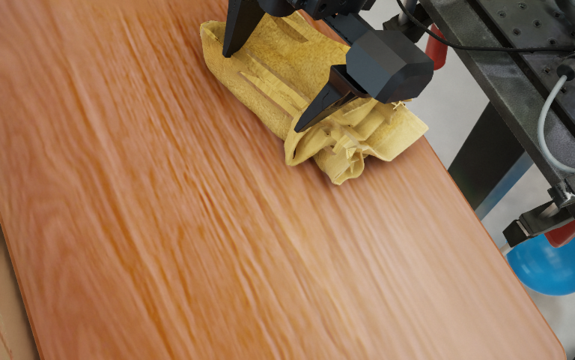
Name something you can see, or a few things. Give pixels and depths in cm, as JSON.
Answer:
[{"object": "grey cable", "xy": [547, 103], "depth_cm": 49.5}]

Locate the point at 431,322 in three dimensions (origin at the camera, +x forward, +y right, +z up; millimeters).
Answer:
(413, 106, -104)

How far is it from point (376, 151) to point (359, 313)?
0.128 metres

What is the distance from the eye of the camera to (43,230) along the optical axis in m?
0.434

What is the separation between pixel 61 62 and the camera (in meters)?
0.498

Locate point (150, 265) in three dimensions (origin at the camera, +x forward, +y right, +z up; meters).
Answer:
(0.425, -0.104, -0.065)

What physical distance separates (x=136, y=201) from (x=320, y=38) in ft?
0.647

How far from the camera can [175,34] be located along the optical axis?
0.514m

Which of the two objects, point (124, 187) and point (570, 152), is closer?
point (124, 187)

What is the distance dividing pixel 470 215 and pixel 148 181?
258 mm

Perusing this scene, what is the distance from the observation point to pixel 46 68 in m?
0.495

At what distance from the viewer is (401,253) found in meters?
0.434

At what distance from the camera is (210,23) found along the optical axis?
46.5cm

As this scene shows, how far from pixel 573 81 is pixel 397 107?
0.687 feet

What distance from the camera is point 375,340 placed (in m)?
0.407

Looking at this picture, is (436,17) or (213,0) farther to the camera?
(436,17)

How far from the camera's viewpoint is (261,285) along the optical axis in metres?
0.421

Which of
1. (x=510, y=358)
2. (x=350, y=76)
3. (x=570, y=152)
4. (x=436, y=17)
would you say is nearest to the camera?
(x=350, y=76)
